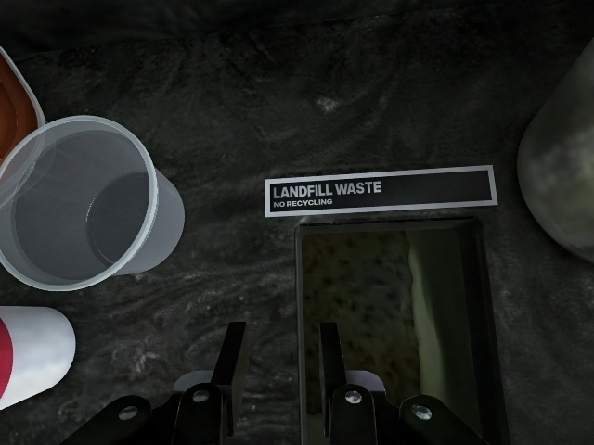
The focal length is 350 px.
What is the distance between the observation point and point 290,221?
0.937 ft

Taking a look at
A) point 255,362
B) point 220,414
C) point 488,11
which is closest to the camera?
point 220,414

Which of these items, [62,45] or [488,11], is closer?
[488,11]

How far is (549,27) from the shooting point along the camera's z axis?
0.291m

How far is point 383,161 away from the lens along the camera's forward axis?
0.286 metres

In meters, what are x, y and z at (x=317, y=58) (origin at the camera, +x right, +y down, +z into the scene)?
(0.018, -0.145, 0.310)

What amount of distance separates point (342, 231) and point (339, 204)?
0.048m

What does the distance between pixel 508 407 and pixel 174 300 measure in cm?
25.9

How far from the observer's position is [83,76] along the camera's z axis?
33.4 centimetres

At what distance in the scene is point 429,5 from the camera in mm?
300

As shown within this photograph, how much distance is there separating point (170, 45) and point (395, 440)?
0.357 meters

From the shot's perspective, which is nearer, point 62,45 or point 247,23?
point 247,23

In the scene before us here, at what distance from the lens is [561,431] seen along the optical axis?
0.238 metres

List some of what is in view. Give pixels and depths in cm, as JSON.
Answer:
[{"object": "plastic food container", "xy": [39, 111], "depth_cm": 28.3}, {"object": "clear plastic tub", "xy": [81, 229], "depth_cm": 29.8}]

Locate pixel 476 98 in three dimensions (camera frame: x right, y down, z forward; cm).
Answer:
(14.7, -10.1, 28.7)

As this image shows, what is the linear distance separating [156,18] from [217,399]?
0.325 m

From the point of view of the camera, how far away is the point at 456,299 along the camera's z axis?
1.869 ft

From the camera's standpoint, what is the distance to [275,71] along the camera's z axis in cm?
31.2
